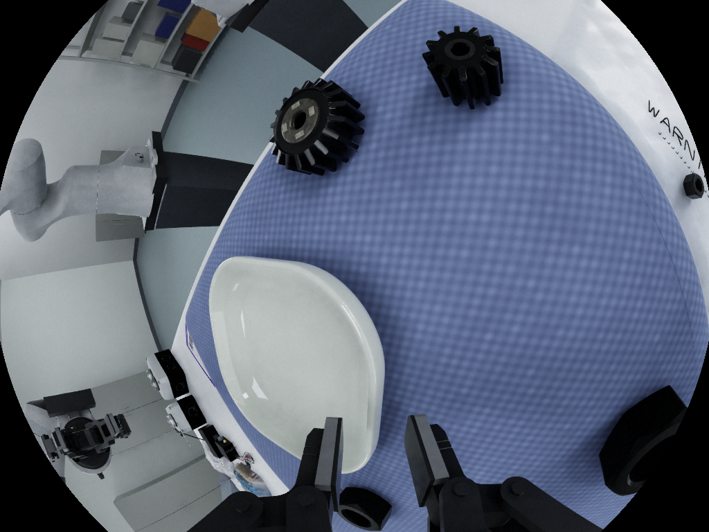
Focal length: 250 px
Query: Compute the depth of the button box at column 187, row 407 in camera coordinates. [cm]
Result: 38.3 centimetres
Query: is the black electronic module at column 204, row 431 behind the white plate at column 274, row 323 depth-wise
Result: yes
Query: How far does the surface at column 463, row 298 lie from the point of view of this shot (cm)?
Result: 10.1 centimetres
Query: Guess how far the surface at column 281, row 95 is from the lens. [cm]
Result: 111.2 centimetres
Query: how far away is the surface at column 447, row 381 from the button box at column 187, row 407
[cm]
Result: 54.0 centimetres
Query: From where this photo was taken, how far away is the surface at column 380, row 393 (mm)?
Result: 106 millimetres
